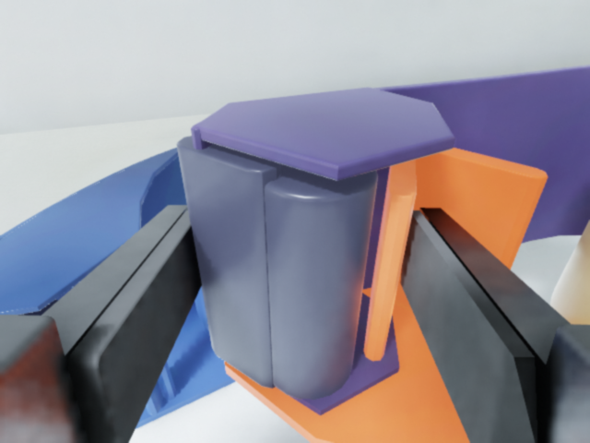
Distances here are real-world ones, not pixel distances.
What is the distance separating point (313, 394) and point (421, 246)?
3.6 cm

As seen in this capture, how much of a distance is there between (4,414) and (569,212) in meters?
0.141

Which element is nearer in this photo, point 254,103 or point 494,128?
point 254,103

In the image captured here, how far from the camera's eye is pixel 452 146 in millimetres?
55

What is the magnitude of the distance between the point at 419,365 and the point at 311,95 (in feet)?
0.202

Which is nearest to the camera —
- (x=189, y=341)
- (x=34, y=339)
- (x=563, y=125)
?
(x=34, y=339)

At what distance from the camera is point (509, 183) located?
0.070 m

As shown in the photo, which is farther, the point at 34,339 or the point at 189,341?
the point at 189,341

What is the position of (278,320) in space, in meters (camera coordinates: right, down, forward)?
(-0.003, 0.017, 0.067)

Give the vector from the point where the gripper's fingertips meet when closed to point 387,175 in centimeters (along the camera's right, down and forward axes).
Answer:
(1.9, -1.5, 0.7)

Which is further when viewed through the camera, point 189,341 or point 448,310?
point 189,341

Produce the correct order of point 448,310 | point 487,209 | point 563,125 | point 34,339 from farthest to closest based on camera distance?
point 563,125
point 487,209
point 448,310
point 34,339

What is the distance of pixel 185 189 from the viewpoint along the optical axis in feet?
0.213

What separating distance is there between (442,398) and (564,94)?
0.076 m

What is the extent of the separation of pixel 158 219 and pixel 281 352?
33mm

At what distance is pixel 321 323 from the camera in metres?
0.065

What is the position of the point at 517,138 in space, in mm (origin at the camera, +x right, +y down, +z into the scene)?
(54, -20, 95)

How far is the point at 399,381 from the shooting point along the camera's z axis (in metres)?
0.082

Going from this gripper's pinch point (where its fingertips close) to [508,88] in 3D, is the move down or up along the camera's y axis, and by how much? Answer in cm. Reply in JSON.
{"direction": "up", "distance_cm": 3.4}

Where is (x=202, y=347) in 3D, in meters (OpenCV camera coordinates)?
(-0.038, 0.052, 0.161)

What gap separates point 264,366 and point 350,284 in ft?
0.091

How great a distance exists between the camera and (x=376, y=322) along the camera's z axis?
0.078 meters

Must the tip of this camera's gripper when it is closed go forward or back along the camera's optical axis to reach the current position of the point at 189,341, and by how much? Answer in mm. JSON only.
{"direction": "forward", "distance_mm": 84}

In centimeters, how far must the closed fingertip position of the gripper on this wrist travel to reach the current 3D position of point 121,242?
7.7

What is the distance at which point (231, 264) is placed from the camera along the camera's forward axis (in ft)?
0.217

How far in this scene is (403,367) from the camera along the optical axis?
0.279 ft

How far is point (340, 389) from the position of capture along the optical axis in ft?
0.257
